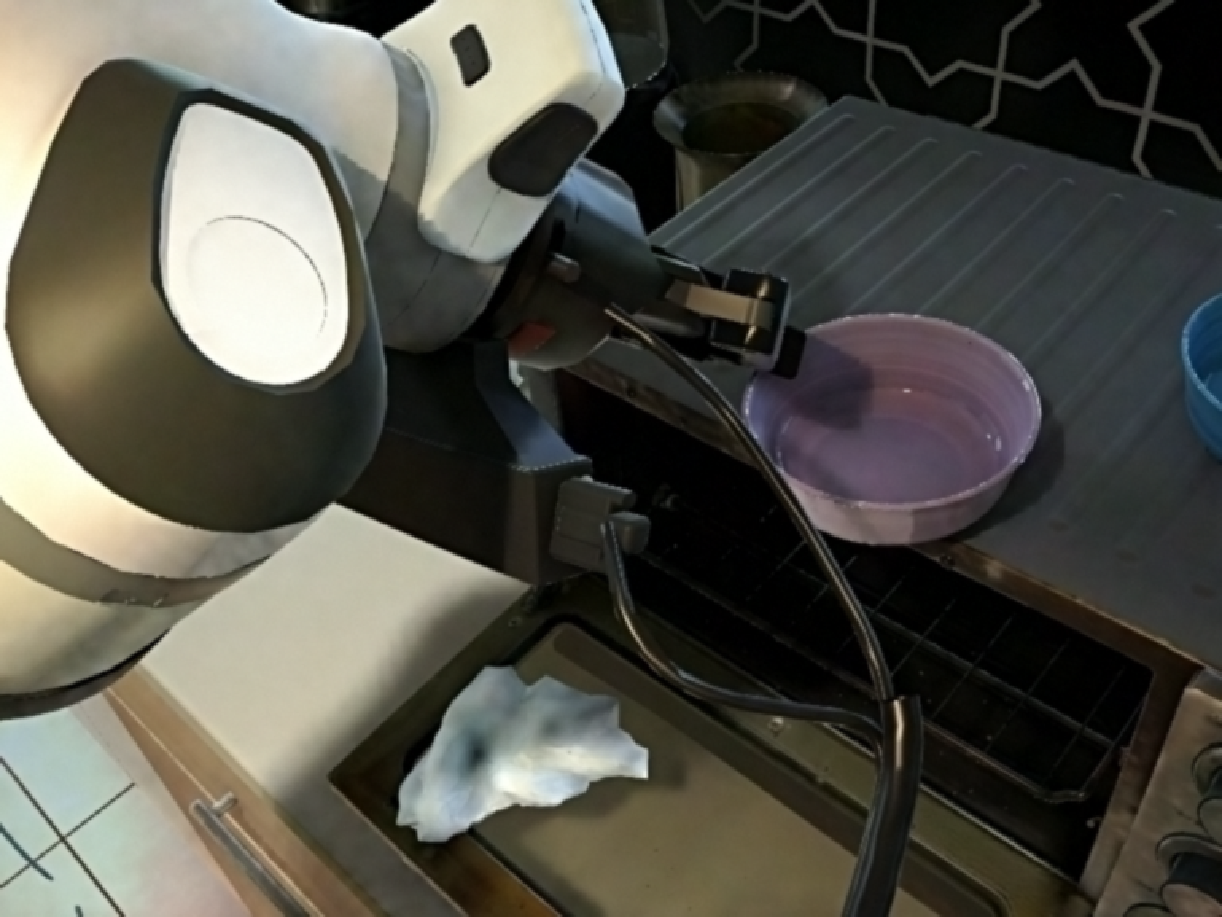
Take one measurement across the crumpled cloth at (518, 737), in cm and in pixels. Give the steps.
Actual size ~ 11.4 cm
Edge pixels: (412, 771), (618, 706)
Size in pixels = sqrt((618 - 412)**2 + (771 - 706)**2) = 216 px
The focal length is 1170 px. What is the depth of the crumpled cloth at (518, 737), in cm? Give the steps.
Distance = focal length * actual size / size in pixels = 1170 * 11.4 / 216 = 61.8 cm
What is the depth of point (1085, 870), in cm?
53.4
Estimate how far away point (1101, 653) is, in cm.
64.4
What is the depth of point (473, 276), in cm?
34.7
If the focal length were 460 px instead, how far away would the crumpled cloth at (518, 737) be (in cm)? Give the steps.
Distance = focal length * actual size / size in pixels = 460 * 11.4 / 216 = 24.3 cm
